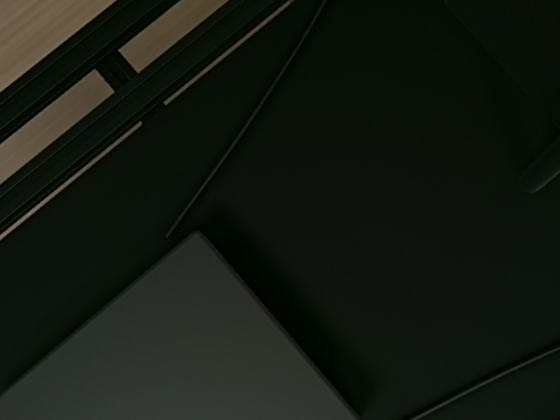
farthest of the spot at pixel (484, 8) and the wire at (305, 34) ... The wire at (305, 34)
estimated 3D distance, the spot at pixel (553, 163) to the wire at (305, 34) ... 295 millimeters
real distance the spot at pixel (61, 403) to the spot at pixel (491, 241) ... 429 millimeters
